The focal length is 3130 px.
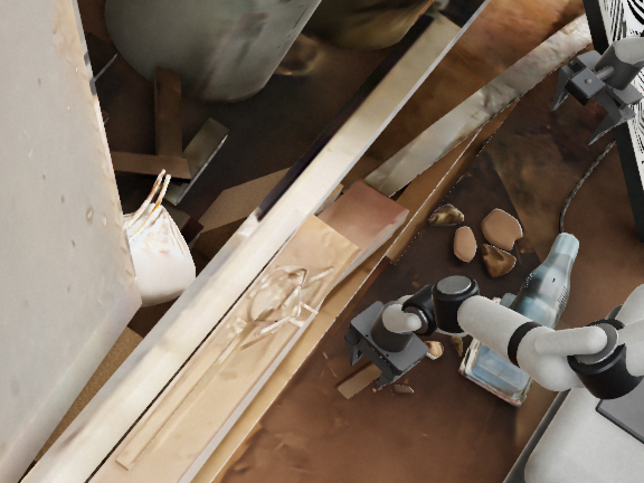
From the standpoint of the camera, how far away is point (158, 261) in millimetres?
4230

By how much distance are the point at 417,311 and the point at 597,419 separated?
0.30 m

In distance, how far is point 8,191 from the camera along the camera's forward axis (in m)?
3.83

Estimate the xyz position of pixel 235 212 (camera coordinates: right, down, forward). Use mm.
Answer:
(-123, -40, 4428)

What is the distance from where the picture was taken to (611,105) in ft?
14.74

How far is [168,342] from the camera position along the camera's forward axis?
4.00 metres

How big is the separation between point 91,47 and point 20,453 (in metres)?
0.95

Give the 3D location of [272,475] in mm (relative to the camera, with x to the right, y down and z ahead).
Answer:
(-67, 317, 4237)

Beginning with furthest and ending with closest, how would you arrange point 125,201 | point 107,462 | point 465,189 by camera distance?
point 465,189, point 125,201, point 107,462

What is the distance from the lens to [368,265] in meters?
4.46

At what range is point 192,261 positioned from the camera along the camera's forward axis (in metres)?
4.29

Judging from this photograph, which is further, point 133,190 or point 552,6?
point 552,6

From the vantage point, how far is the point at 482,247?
15.397ft

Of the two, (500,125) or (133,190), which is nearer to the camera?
(133,190)

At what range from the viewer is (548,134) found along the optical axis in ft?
16.22

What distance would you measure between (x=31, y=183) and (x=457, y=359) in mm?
880

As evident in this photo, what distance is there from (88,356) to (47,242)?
0.593 feet
